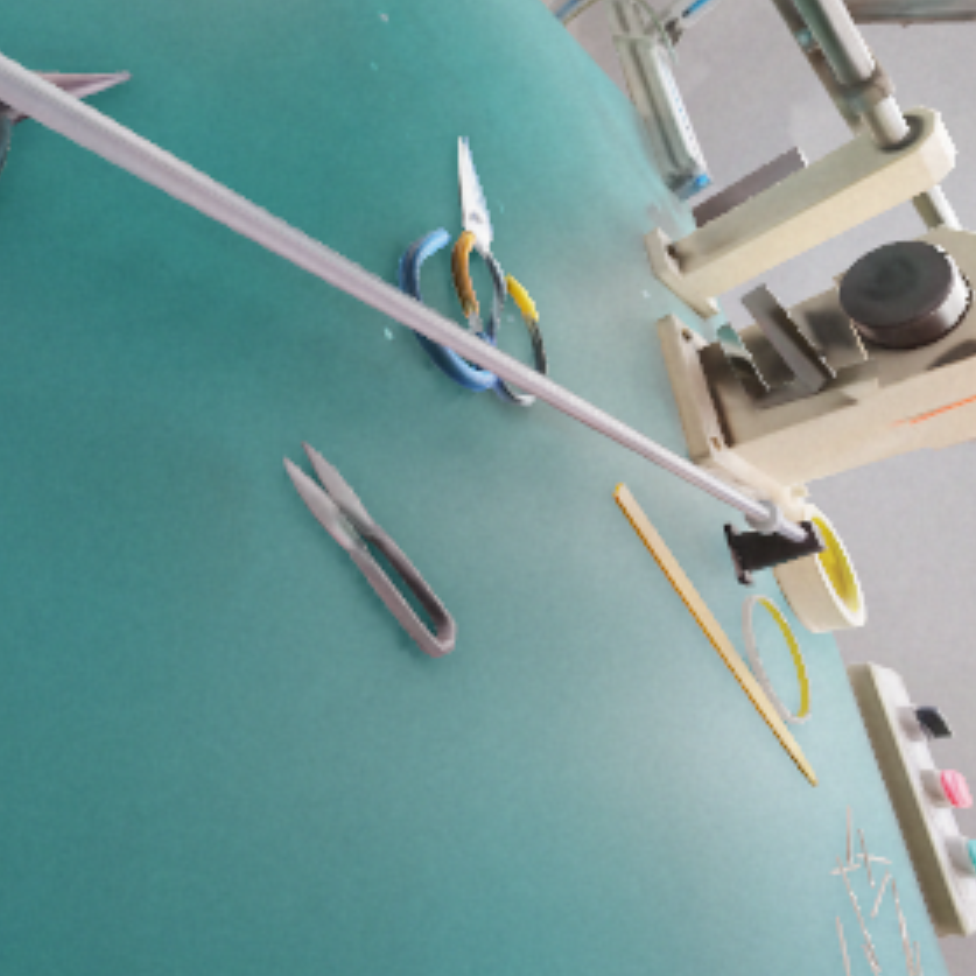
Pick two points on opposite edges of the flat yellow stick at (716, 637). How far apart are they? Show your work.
Actual size ≈ 23.1 cm
Endpoints: (616, 486), (815, 786)
Size in pixels = √((815 - 616)² + (786 - 486)²) = 360 px
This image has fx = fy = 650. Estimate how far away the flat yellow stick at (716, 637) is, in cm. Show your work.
Distance = focal length × actual size / size in pixels = 650 × 23.1 / 360 = 41.7 cm
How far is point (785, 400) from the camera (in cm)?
47.2
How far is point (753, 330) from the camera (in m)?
0.518
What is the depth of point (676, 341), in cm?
53.1
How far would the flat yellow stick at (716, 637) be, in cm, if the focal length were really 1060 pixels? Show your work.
Distance = focal length × actual size / size in pixels = 1060 × 23.1 / 360 = 68.0 cm
